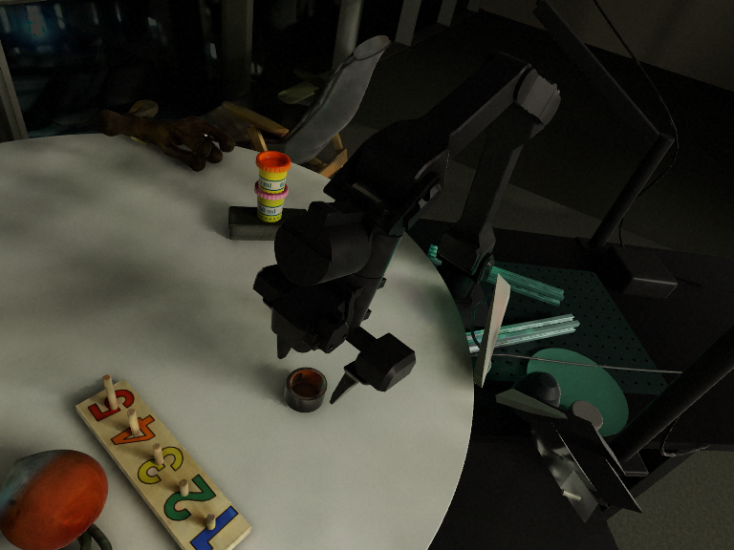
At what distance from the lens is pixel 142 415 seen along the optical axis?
0.486 metres

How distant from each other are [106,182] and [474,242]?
0.606 meters

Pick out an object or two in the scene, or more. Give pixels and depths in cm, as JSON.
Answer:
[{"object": "chair", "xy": [314, 129], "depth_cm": 222.3}, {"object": "yellow container", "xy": [272, 179], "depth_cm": 68.9}, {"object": "wooden peg board", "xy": [132, 451], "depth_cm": 45.7}, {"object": "tape roll", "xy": [293, 376], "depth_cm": 54.8}]

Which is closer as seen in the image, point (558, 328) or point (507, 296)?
point (507, 296)

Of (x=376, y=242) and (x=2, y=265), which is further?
(x=2, y=265)

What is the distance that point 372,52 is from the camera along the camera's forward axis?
2115 millimetres

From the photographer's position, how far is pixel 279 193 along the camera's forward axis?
0.709 m

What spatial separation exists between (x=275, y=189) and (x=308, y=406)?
331 millimetres

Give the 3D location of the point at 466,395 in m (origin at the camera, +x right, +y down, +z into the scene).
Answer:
(0.127, 0.154, 0.605)

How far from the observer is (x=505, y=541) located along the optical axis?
131.5 centimetres

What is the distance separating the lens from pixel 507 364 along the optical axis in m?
0.776

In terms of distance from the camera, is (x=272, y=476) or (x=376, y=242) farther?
(x=272, y=476)

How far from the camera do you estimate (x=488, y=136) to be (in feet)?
2.011

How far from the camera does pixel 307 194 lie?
0.878 m

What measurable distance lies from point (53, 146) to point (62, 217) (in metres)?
0.214

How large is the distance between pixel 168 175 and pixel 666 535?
1.963 meters

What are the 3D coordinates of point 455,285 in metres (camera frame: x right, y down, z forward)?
(0.151, 0.019, 0.808)

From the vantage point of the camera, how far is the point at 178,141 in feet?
2.890
